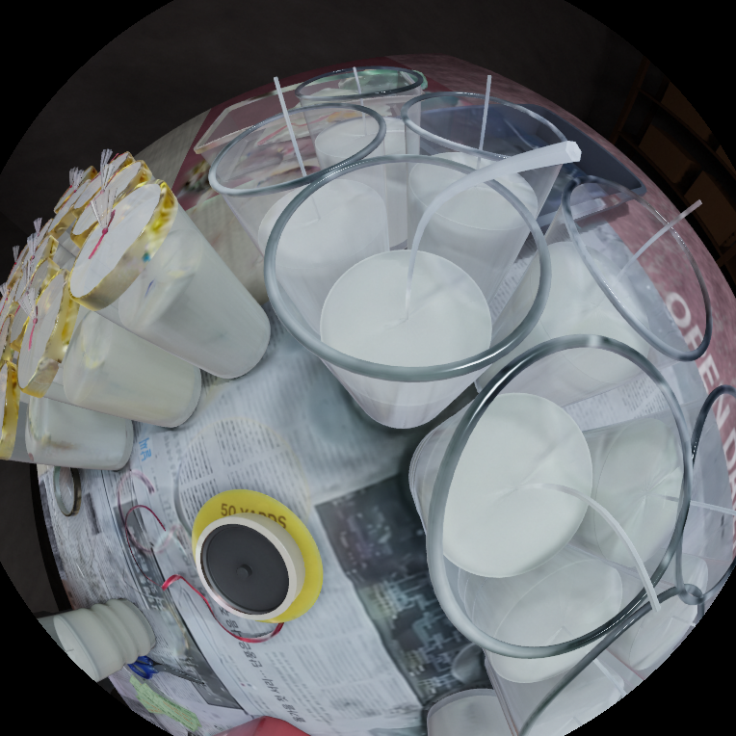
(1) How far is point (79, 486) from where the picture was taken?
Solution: Roughly 21.0 centimetres
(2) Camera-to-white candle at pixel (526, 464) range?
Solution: Roughly 9.4 centimetres
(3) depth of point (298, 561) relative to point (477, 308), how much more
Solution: Roughly 4.8 centimetres
